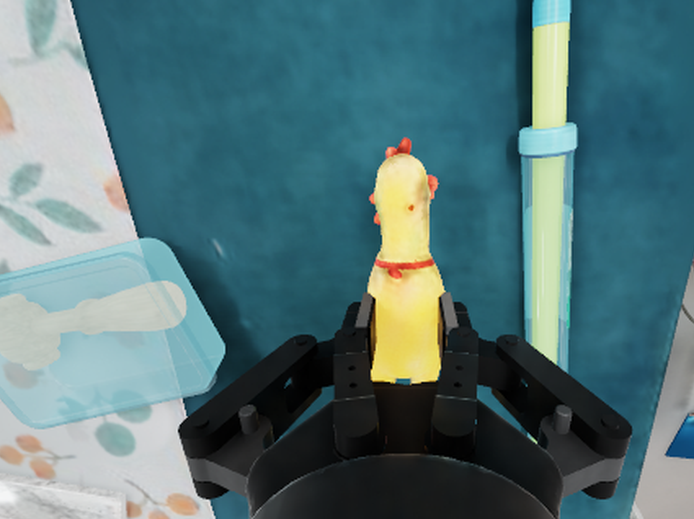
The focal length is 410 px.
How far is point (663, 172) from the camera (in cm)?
24.6
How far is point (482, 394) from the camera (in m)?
0.314
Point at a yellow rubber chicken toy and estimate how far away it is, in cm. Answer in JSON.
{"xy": [402, 279], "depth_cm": 19.1}
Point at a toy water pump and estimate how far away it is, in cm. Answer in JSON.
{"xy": [552, 327], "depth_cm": 25.6}
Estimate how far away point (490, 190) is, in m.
0.251
